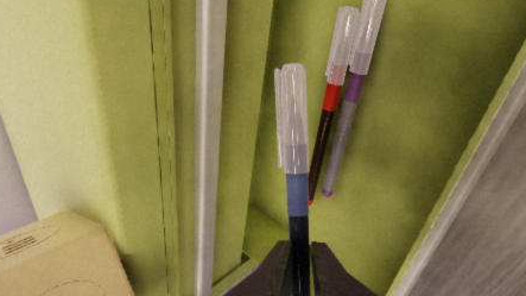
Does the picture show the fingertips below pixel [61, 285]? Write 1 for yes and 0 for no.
0.
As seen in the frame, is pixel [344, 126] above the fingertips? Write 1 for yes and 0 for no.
1.
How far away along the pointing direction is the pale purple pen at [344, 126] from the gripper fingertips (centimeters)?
About 9.2 cm, forward only.
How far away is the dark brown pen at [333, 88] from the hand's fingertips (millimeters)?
Roughly 107 mm.
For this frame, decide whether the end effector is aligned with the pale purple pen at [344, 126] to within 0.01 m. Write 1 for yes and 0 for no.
0
